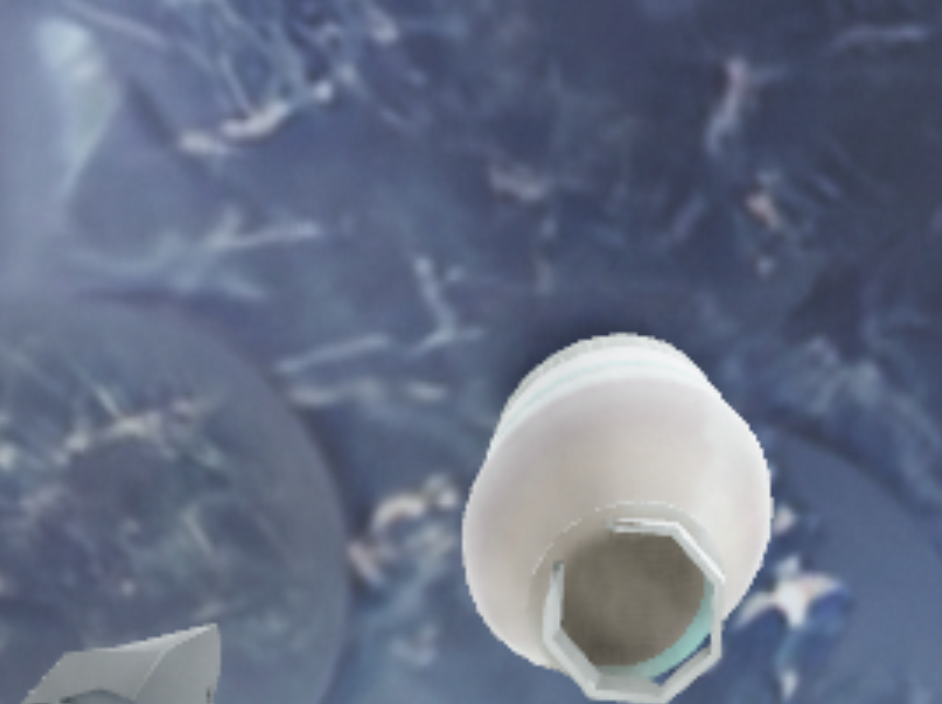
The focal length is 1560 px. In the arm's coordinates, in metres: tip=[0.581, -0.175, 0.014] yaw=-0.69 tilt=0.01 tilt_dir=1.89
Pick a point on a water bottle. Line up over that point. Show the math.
Water bottle: pixel (604, 513)
Where the gripper would land: (572, 568)
Error right in the image ≈ 0.006 m
Error up in the image ≈ 0.009 m
Image right, in the arm's axes = (cos(yaw), sin(yaw)) = (cos(-0.69), sin(-0.69)) = (0.771, -0.637)
Image up, in the arm's axes = (-sin(yaw), cos(yaw)) = (0.637, 0.771)
Move = error right × image right + error up × image up = 0.006 × (0.771, -0.637) + 0.009 × (0.637, 0.771) = (0.010, 0.003) m
Goal = tip + move = (0.581, -0.175) + (0.010, 0.003) = (0.591, -0.172) m
Distance to move = √(0.010² + 0.003²) = 0.010 m
Lined up before moving (within 0.02 m)? 0.010 < 0.02, so yes
